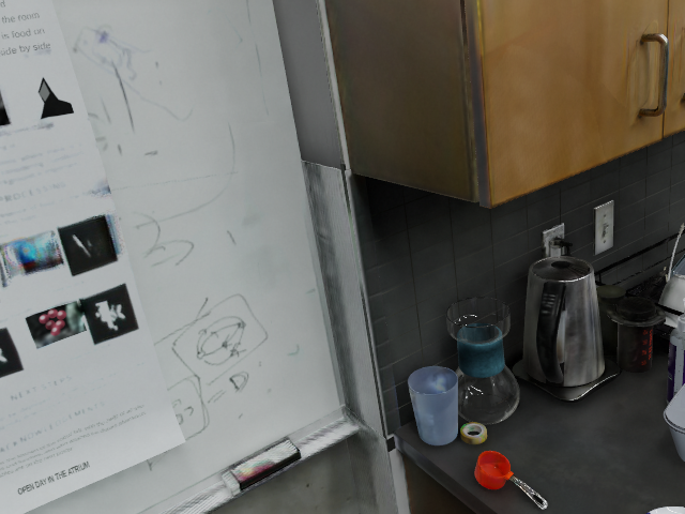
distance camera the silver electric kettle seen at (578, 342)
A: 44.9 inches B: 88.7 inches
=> A
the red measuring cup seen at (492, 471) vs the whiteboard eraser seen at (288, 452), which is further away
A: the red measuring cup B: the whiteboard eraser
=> B
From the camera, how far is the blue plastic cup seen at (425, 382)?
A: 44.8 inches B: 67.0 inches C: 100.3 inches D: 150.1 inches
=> A
